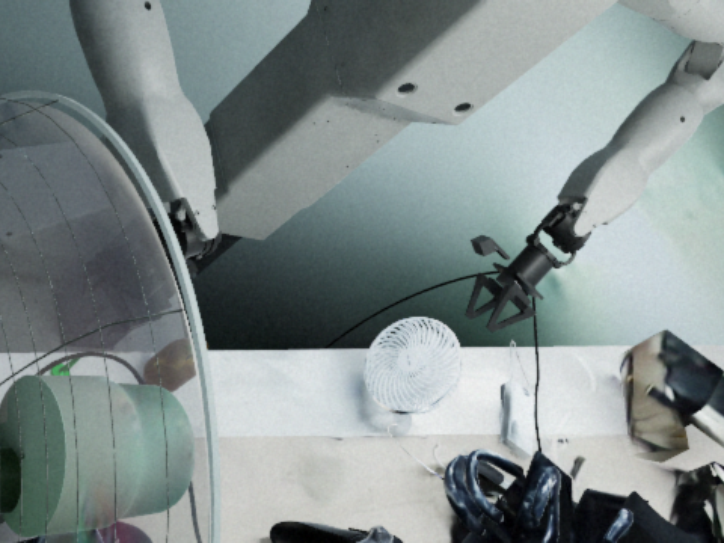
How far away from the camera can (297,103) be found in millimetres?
1513

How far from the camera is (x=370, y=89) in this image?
55.15 inches

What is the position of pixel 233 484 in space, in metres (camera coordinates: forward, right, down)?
(1.502, -0.193, 0.320)

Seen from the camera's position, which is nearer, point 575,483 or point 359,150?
point 359,150

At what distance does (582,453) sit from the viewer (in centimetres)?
217.3

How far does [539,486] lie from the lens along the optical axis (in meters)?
1.760

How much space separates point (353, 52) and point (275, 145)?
0.669 feet

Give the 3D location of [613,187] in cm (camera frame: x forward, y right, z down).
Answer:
(170.0, 41.9, -14.0)

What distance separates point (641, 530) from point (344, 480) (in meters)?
0.599

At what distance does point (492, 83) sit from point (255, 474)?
26.90 inches

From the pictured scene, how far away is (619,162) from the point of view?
1704 millimetres

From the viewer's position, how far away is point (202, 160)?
120.3 cm

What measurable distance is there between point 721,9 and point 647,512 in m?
0.918

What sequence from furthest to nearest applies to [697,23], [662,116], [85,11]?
[662,116] > [697,23] > [85,11]

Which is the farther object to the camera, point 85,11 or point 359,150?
point 359,150

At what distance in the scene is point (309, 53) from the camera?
150.6cm

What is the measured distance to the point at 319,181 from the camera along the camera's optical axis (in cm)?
167.6

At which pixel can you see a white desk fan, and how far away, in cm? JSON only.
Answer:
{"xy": [411, 370], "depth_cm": 167.0}
